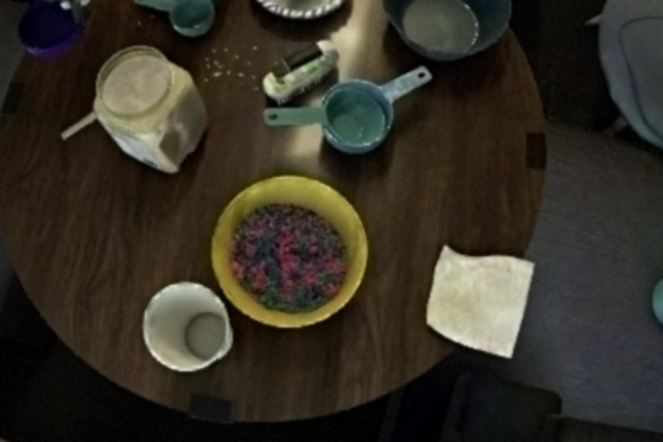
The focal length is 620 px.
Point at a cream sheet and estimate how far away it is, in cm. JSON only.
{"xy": [490, 289], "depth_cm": 74.7}
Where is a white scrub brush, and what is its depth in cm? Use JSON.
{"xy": [279, 86], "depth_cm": 78.8}
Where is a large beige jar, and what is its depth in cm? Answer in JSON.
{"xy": [140, 102], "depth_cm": 67.3}
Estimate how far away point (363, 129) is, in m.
0.80
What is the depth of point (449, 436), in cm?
120.7
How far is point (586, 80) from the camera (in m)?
2.10
